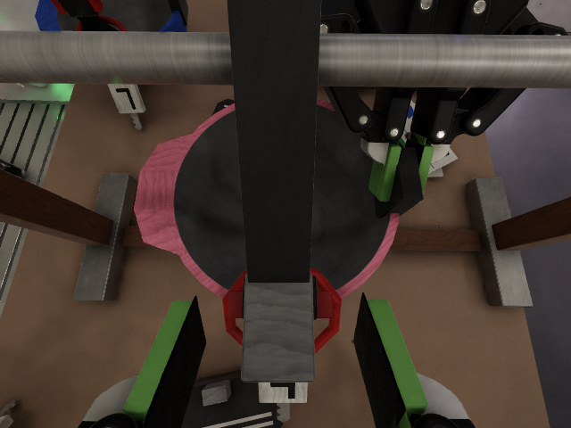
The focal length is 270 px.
From the lens, pixel (144,142) is about 37.3 centimeters away.
The distance from the camera to pixel (268,368) is 8.0 centimeters.
With pixel (243,413) set to zero depth, pixel (16,118) sits at 28.1 centimeters.
Looking through the camera, pixel (119,23) is about 29.8 centimeters away.
In this photo, of pixel (4,39) and pixel (425,214), the more distant one is pixel (425,214).
As the crow flies, pixel (425,214) to pixel (144,142) is 38.3 centimeters.
